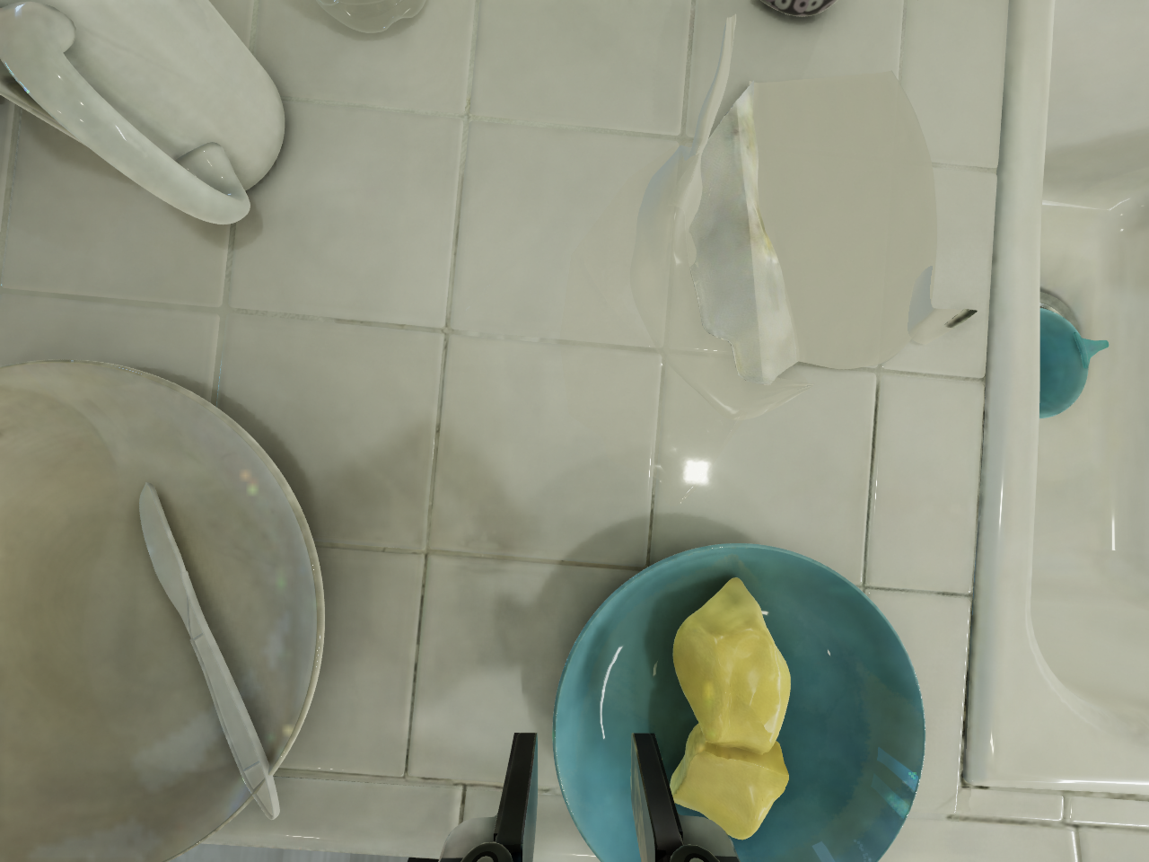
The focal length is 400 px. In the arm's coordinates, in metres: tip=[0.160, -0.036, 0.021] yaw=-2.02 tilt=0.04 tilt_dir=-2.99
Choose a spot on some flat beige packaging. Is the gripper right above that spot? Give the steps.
Flat beige packaging: at (862, 216)
Going straight down, the gripper lands at: (580, 677)
Error right in the picture ≈ 0.147 m
Error up in the picture ≈ 0.216 m
Picture right, in the arm's axes = (cos(yaw), sin(yaw)) = (cos(-2.02), sin(-2.02)) = (-0.434, -0.901)
Picture up, in the arm's axes = (-sin(yaw), cos(yaw)) = (0.901, -0.434)
Move = error right · picture right + error up · picture up = 0.147 · (-0.434, -0.901) + 0.216 · (0.901, -0.434) = (0.131, -0.226) m
Goal = tip + move = (0.160, -0.036) + (0.131, -0.226) = (0.291, -0.262) m
Distance to move = √(0.131² + (-0.226)²) = 0.261 m
Lined up (within 0.02 m)? 0.261 ≥ 0.02, so no
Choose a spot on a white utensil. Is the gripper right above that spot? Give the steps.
White utensil: at (236, 722)
Going straight down, the gripper lands at: (580, 677)
Error right in the picture ≈ -0.145 m
Error up in the picture ≈ -0.015 m
Picture right, in the arm's axes = (cos(yaw), sin(yaw)) = (cos(-2.02), sin(-2.02)) = (-0.434, -0.901)
Picture up, in the arm's axes = (-sin(yaw), cos(yaw)) = (0.901, -0.434)
Move = error right · picture right + error up · picture up = -0.145 · (-0.434, -0.901) + (-0.015) · (0.901, -0.434) = (0.049, 0.137) m
Goal = tip + move = (0.160, -0.036) + (0.049, 0.137) = (0.209, 0.101) m
Distance to move = √(0.049² + 0.137²) = 0.145 m
Lined up (within 0.02 m)? 0.145 ≥ 0.02, so no
